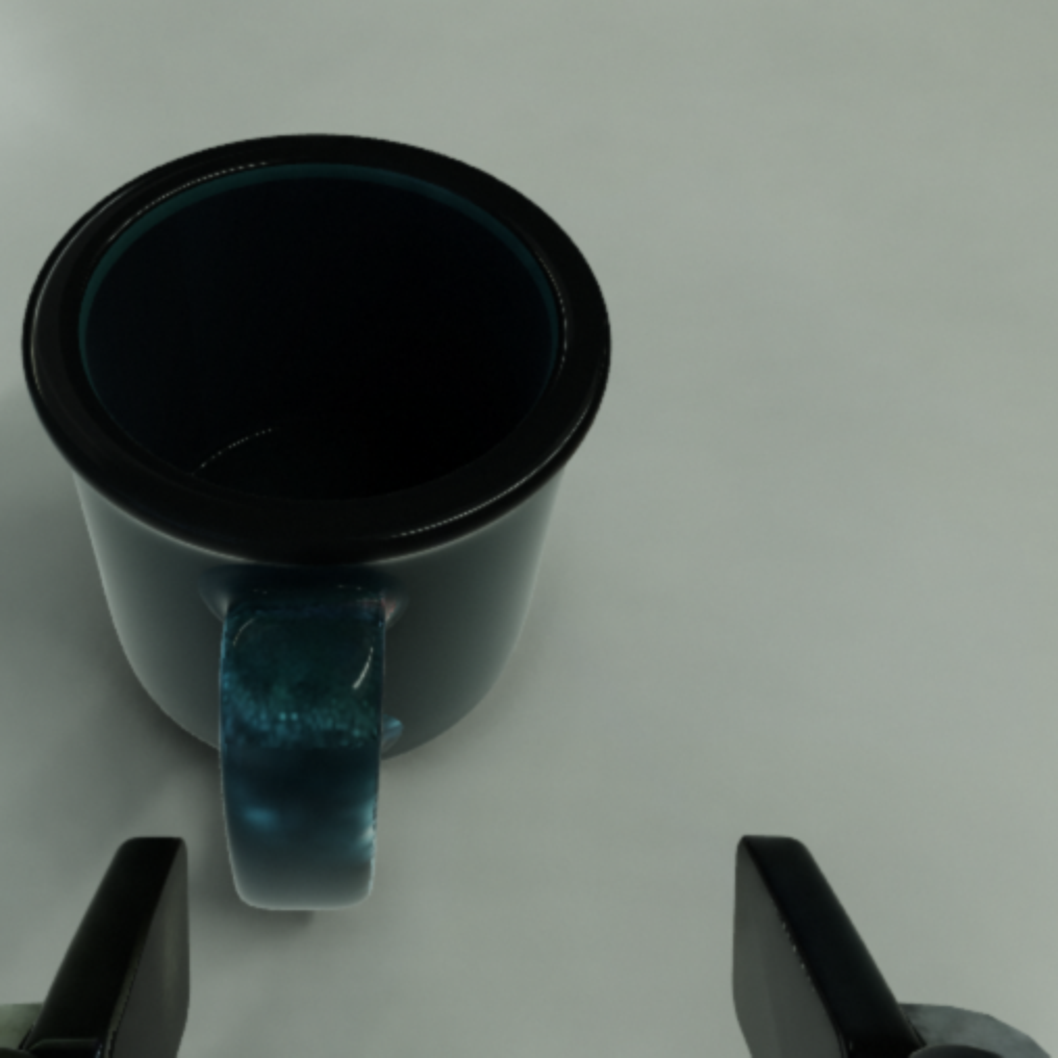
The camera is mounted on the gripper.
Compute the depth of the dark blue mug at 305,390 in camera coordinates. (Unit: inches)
11.3in

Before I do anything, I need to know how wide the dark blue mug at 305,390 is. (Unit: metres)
0.098m

